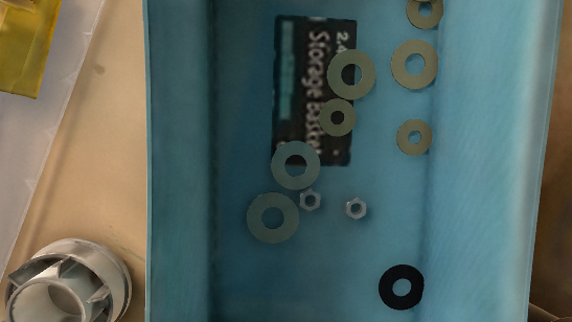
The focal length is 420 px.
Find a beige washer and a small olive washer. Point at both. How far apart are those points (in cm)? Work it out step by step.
Beige washer: pixel (367, 74), depth ≈ 19.5 cm
Small olive washer: pixel (343, 127), depth ≈ 19.9 cm
Difference in the image plane ≈ 2.6 cm
Depth difference = 19.9 − 19.5 = 0.4 cm
Total distance = √(difference in the image plane² + depth difference²) = √(2.6² + 0.4²) = 2.6 cm
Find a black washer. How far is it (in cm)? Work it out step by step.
Location: (391, 273)
Edges: (401, 264), (401, 310)
Span in the image = 310 − 264 = 46 px
Real span ≈ 2.5 cm
Depth = focal length × real span / span in the image = 420 × 2.5 / 46 = 22.8 cm
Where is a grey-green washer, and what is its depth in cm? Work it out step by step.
Location: (304, 148)
Edges: (270, 165), (319, 165)
Span in the image = 319 − 270 = 49 px
Real span ≈ 2.3 cm
Depth = focal length × real span / span in the image = 420 × 2.3 / 49 = 19.7 cm
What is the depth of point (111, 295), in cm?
18.9
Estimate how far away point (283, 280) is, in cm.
21.1
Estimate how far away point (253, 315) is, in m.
0.213
